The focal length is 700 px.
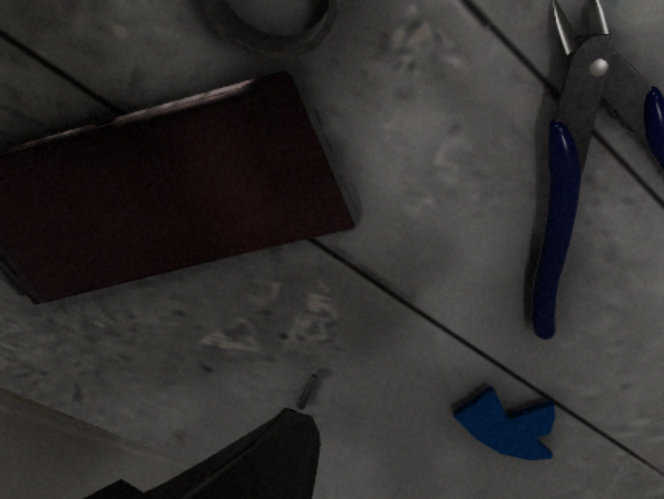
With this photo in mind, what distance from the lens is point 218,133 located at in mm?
216

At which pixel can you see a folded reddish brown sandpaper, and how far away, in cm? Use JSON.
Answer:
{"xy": [230, 161], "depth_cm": 22.1}

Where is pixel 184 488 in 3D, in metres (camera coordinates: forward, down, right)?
(0.108, 0.034, -0.020)

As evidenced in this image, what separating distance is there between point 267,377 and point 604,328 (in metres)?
0.13

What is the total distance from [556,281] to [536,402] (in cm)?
7.3

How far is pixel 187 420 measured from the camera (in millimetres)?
300

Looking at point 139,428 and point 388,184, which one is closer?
point 388,184

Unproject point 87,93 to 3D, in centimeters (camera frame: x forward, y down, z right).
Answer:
(22.0, -4.3, -6.4)

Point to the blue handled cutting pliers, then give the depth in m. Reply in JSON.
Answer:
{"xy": [581, 81], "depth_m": 0.191}

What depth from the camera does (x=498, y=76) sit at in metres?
0.20

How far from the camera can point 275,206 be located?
0.23 m

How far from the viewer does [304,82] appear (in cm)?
21.0

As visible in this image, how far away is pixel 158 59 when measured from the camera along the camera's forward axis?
0.694 feet

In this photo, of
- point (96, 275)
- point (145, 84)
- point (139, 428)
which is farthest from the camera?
point (139, 428)

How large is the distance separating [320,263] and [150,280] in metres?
0.06

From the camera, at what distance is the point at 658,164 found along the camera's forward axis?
0.21m

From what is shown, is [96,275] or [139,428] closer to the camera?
[96,275]

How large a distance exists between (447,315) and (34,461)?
23.34 inches

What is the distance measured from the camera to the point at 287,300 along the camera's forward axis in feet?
0.85
